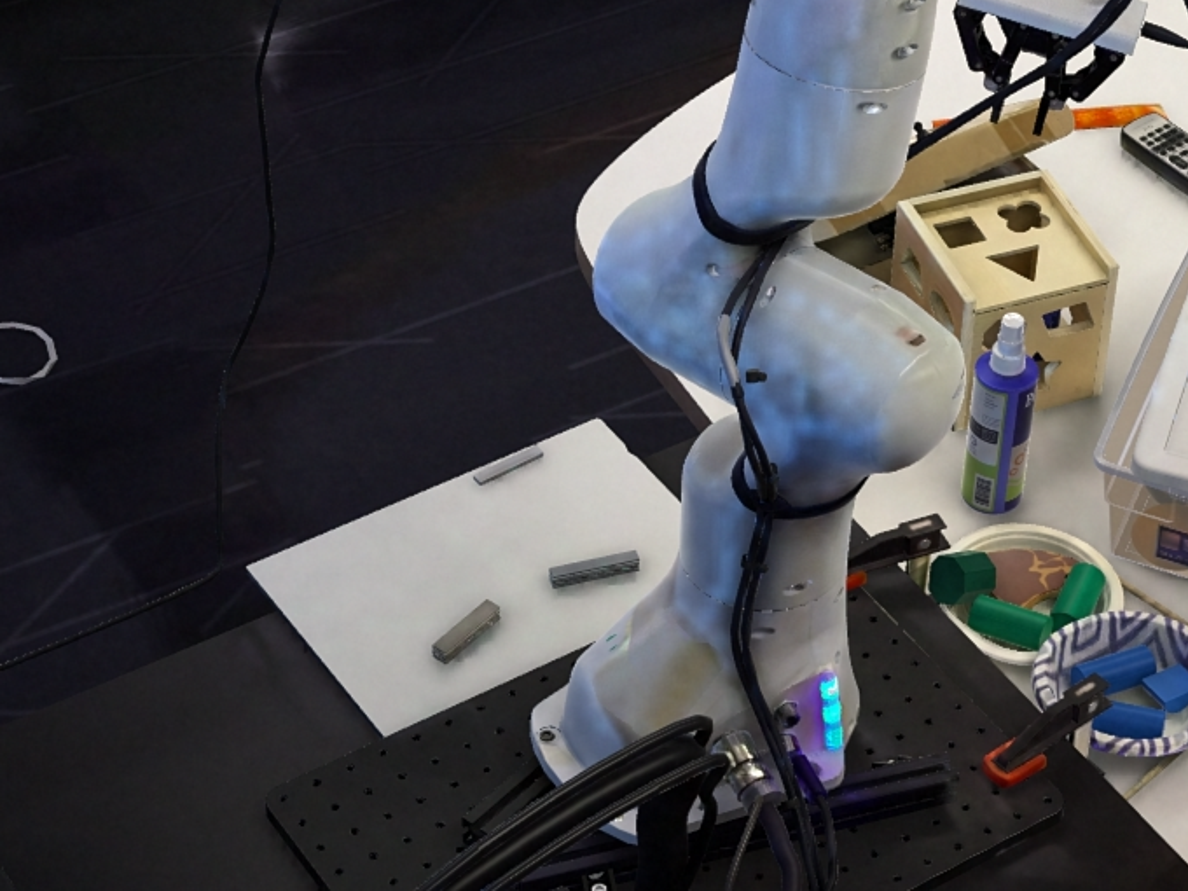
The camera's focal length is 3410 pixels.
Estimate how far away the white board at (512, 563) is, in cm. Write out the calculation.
Physical size: about 29.9 cm
Endpoints: (311, 653), (670, 493)
Size in pixels = sqrt((670 - 311)^2 + (653 - 493)^2) = 393 px
Depth = focal length * physical size / size in pixels = 3410 * 29.9 / 393 = 259.4 cm
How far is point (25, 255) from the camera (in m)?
4.100
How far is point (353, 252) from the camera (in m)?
4.145
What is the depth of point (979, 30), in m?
2.593
